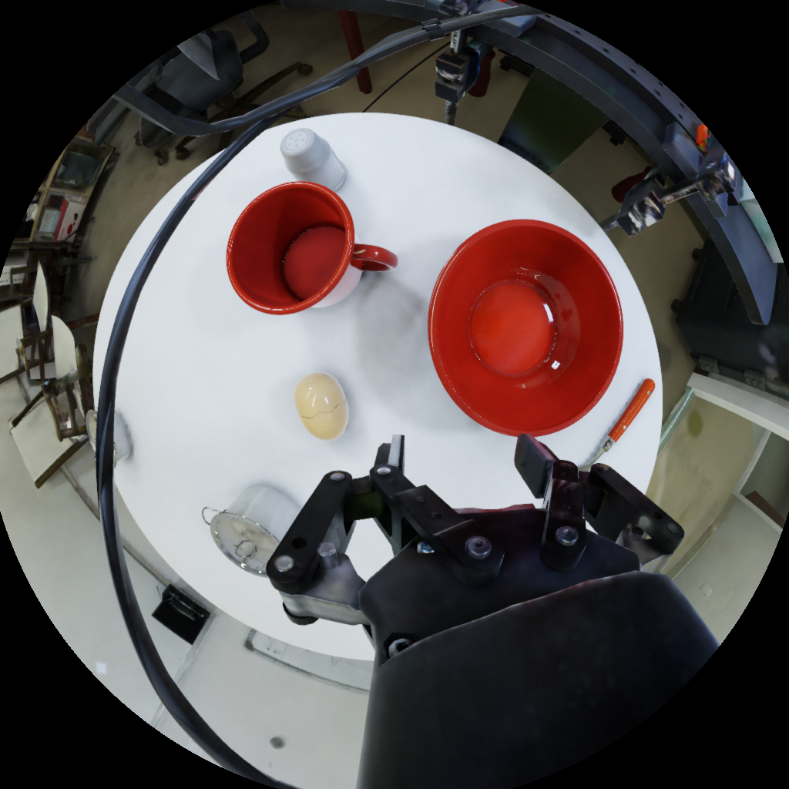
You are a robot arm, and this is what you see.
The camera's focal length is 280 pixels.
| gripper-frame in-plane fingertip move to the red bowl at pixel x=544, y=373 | Right: 94 mm, then up: 28 mm. |
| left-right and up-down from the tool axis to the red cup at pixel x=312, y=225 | Left: 117 mm, then up: 160 mm. |
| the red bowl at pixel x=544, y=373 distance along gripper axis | 87 mm. |
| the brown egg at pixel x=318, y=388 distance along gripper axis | 60 mm. |
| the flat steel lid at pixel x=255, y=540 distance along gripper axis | 32 mm. |
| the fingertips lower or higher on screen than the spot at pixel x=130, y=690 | Higher. |
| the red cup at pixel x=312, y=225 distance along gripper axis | 94 mm. |
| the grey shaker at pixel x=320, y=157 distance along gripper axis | 43 mm. |
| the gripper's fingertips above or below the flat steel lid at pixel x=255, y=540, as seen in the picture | Above. |
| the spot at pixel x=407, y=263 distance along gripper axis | 98 mm. |
